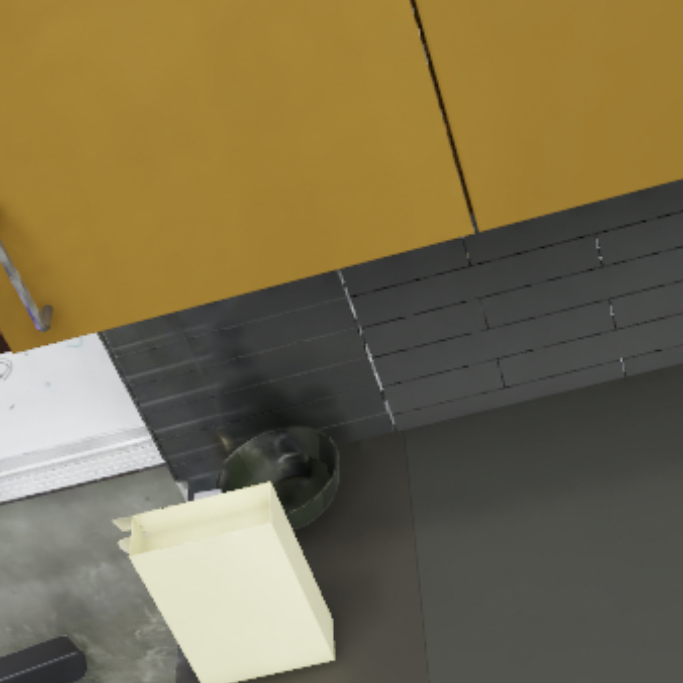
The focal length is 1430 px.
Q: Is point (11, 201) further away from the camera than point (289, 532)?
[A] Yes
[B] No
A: [B]
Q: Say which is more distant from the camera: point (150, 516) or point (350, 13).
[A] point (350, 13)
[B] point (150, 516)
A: [B]
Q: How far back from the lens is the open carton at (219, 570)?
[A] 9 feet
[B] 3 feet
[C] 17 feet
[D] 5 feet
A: [D]
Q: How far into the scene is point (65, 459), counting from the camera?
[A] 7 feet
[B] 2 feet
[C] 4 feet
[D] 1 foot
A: [A]
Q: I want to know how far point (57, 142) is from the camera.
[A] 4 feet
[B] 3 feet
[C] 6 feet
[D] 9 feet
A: [A]
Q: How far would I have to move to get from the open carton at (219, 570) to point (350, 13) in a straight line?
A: 2 feet
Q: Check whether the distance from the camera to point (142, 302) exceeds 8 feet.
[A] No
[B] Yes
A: [A]
